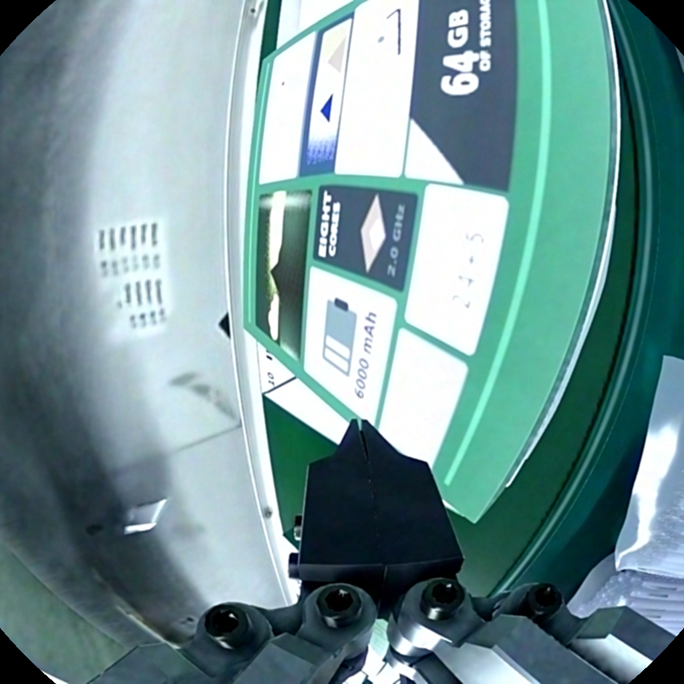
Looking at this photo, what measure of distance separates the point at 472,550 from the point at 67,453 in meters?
0.496

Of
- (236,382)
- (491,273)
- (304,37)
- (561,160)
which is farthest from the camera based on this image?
(236,382)

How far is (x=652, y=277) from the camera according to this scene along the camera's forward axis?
100 mm

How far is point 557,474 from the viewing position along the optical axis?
0.559 feet

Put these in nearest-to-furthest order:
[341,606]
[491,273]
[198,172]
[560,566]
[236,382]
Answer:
1. [341,606]
2. [491,273]
3. [560,566]
4. [198,172]
5. [236,382]

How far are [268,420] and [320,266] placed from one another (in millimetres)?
350

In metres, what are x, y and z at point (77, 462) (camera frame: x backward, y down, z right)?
(-0.283, 0.163, -0.357)

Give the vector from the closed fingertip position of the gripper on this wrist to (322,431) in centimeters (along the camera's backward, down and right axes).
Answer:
(-19.8, 6.3, -2.5)

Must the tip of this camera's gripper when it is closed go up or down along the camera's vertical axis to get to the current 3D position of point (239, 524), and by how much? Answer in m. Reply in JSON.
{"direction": "down", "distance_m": 0.338}

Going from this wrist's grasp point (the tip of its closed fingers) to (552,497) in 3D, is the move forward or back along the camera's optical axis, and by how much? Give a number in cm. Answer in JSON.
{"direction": "forward", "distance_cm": 7.6}

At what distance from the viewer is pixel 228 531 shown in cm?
50.1

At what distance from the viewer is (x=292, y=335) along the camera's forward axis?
0.216 meters

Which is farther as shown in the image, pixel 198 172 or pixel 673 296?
pixel 198 172

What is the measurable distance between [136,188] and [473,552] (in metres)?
0.541

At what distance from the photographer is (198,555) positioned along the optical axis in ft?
1.496

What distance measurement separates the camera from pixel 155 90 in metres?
0.238

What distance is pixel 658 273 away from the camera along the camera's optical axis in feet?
0.334

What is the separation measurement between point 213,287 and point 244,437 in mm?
253

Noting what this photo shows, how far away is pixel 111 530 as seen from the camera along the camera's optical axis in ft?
1.064

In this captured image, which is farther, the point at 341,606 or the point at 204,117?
the point at 204,117

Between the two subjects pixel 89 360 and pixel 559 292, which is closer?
pixel 559 292

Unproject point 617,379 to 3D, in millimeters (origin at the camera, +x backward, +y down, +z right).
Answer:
(-125, 21, 157)

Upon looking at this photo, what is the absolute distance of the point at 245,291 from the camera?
0.274 metres

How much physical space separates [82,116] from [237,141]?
21.5 cm

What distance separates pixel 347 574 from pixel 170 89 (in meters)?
0.466

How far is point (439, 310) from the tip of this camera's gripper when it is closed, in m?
0.055

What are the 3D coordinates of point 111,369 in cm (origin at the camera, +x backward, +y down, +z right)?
(-30.8, 3.4, -28.7)
